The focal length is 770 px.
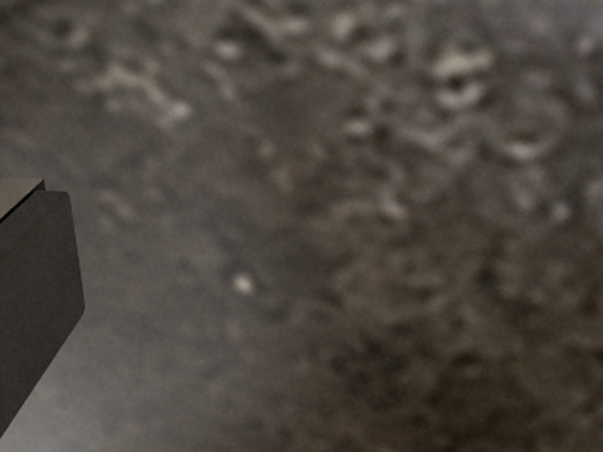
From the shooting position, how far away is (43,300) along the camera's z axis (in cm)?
7.2

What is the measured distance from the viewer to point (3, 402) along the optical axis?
0.213 feet

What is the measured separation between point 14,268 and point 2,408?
1.2cm

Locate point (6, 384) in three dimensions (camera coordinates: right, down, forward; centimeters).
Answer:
(-2.5, 1.3, 6.5)

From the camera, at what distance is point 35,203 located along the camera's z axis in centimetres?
7.4

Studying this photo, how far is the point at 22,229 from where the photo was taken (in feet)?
0.225

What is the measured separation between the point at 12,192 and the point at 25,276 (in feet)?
0.037

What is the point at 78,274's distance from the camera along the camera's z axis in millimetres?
81

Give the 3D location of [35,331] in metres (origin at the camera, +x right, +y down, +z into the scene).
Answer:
(-0.024, 0.010, 0.071)

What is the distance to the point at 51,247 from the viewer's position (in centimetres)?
7.3

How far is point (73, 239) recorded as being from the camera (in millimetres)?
79

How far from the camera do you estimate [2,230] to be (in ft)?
0.224

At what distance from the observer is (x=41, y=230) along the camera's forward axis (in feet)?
0.234

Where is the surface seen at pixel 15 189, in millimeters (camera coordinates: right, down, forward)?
(-28, -4, 76)
